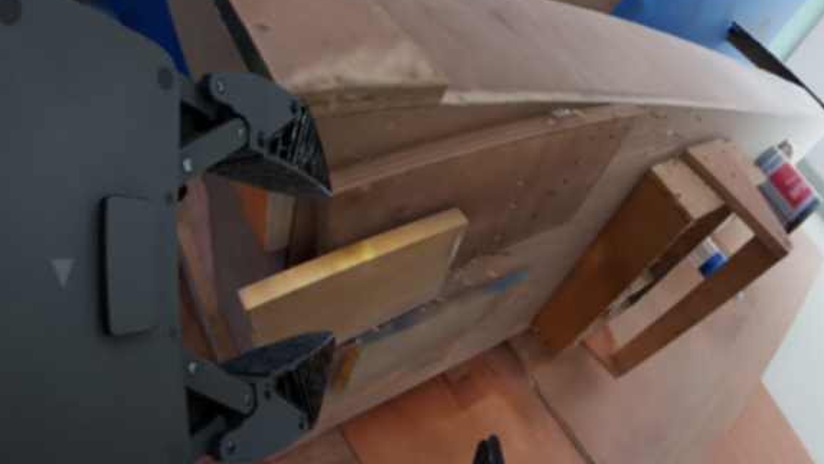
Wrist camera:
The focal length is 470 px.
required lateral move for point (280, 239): left
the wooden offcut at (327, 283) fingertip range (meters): 0.09
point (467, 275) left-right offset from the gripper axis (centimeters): 2 to the right
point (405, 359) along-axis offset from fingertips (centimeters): 38
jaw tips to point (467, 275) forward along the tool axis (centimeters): 33
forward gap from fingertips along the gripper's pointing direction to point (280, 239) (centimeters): 7
